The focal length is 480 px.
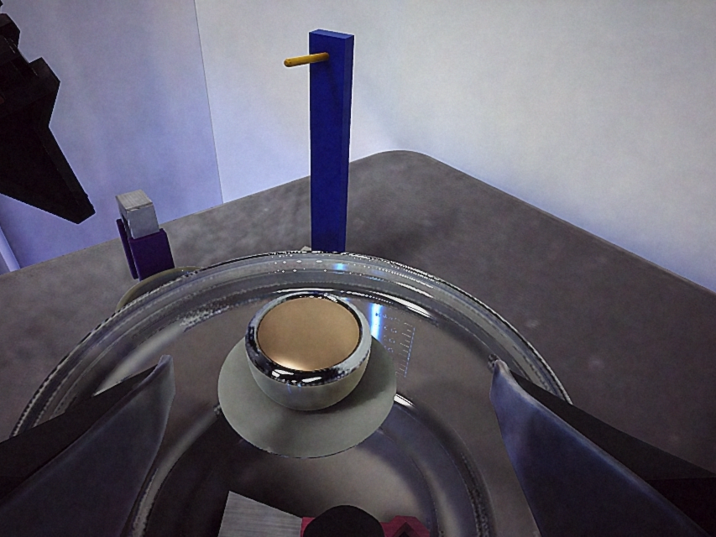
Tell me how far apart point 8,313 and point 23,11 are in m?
0.795

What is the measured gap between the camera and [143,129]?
46.56 inches

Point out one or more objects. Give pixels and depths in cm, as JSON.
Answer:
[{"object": "stand", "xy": [331, 108], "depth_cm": 37.1}]

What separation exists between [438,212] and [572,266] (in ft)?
0.558

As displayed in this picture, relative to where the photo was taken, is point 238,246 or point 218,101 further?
point 218,101

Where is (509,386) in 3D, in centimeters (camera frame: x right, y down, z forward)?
(3.8, 2.9, 12.0)

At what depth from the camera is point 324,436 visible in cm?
16.9

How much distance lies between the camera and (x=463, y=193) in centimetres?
65.3

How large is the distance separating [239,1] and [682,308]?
950 mm

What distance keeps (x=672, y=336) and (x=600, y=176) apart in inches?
7.88

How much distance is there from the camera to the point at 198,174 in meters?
1.347

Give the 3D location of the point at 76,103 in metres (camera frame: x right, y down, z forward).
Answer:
(-0.624, -0.366, 1.057)

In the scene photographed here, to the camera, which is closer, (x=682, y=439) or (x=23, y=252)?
(x=682, y=439)

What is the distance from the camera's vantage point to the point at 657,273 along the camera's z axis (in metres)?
0.531

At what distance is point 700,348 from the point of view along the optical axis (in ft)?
1.458

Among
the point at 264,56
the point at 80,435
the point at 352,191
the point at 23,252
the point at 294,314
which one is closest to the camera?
the point at 80,435

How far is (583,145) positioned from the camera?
56.1 cm

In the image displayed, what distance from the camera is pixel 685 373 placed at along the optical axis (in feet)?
1.375
